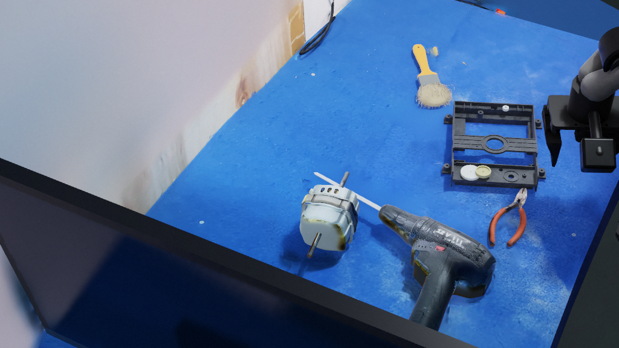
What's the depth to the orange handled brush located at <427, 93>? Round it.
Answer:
5 feet
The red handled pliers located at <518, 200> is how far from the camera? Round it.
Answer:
5 feet
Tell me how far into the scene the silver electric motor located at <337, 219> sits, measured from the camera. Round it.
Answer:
4 feet
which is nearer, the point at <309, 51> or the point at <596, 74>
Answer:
the point at <596, 74>
